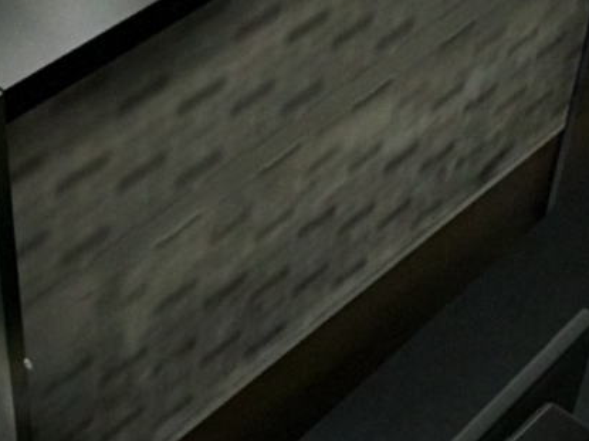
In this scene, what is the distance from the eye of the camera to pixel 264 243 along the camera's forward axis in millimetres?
1149

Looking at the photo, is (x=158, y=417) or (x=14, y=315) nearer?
(x=14, y=315)

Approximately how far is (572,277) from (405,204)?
0.580 feet

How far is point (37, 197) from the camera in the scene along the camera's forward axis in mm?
925

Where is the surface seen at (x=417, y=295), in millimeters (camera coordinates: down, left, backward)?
(60, -99, -1411)

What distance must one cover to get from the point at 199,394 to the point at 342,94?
23.1cm

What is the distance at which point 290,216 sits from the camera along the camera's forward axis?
3.796ft

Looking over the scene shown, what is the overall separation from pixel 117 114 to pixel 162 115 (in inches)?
1.61

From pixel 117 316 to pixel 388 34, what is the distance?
0.834 feet

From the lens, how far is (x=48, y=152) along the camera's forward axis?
911 millimetres

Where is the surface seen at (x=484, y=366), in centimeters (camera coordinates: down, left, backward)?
(10.9, -14.2, -131.2)

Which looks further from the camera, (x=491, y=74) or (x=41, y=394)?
(x=491, y=74)

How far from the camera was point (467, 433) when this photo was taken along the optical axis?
0.766m

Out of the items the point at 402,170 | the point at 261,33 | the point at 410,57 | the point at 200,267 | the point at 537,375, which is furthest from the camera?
the point at 402,170

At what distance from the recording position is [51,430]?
1.064 metres

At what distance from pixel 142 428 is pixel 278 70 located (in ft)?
0.873

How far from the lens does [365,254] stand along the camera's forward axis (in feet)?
4.202

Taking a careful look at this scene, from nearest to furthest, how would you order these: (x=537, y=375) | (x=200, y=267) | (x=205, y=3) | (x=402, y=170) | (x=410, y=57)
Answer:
(x=537, y=375) < (x=205, y=3) < (x=200, y=267) < (x=410, y=57) < (x=402, y=170)

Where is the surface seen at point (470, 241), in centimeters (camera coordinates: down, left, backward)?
(1.7, -14.4, -143.7)

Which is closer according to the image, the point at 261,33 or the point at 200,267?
the point at 261,33

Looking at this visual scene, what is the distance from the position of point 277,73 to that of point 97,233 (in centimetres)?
15.0

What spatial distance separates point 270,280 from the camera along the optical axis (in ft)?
3.884

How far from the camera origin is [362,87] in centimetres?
114.0
